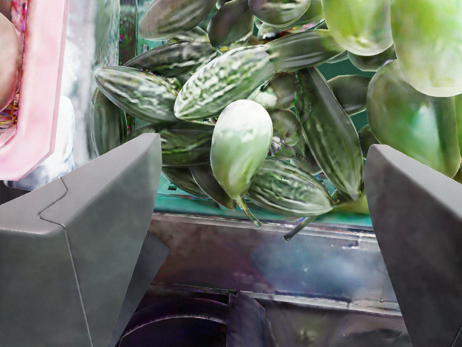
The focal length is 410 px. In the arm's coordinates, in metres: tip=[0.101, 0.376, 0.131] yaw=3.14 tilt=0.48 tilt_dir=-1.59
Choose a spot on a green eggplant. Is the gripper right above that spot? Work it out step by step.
Green eggplant: pixel (245, 123)
Going straight down, the gripper lands at: (246, 146)
Offset right in the image ≈ -0.001 m
Offset up in the image ≈ 0.014 m
Image right, in the arm's axes = (cos(yaw), sin(yaw)) = (cos(3.14), sin(3.14)) = (-1.000, 0.002)
Image up, in the arm's axes = (-sin(yaw), cos(yaw)) = (-0.002, -1.000)
Move = offset right · image right + offset up · image up = -0.001 · (-1.000, 0.002) + 0.014 · (-0.002, -1.000) = (0.001, -0.014) m
New position = tip + move = (0.101, 0.376) + (0.001, -0.014) = (0.102, 0.362) m
Length of the move = √(0.001² + (-0.014)²) = 0.014 m
Lined up (within 0.02 m)? 0.014 < 0.02, so yes
